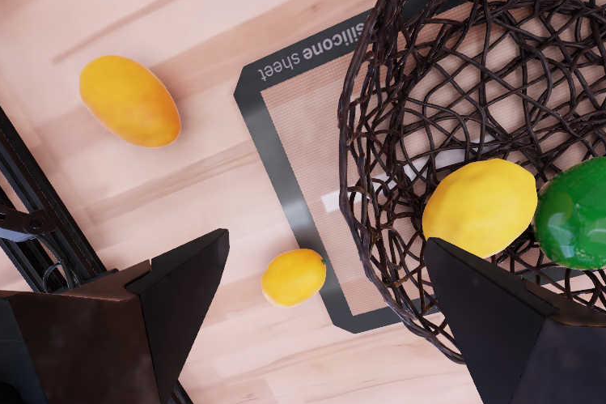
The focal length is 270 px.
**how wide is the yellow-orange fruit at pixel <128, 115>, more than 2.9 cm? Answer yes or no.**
yes

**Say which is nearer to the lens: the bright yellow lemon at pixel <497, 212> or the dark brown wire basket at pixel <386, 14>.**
the dark brown wire basket

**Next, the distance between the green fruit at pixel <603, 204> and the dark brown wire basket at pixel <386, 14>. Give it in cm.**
19.3 cm

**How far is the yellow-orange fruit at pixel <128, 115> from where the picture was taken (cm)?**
20.5 cm

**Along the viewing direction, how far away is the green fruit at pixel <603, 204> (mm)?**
182 mm

